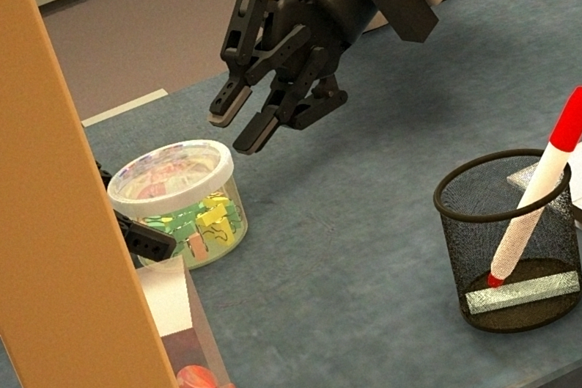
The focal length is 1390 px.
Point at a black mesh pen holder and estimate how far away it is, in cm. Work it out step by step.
Pixel: (550, 312)
Edge pixels: (449, 256), (575, 226)
Apparent size = √((575 - 449)² + (256 - 226)²) = 130 px
Real size ≈ 8.3 cm
Depth = focal length × real size / apparent size = 1390 × 8.3 / 130 = 88.7 cm
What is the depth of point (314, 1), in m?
1.115
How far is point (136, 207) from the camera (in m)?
1.028
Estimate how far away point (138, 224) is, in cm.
102.6
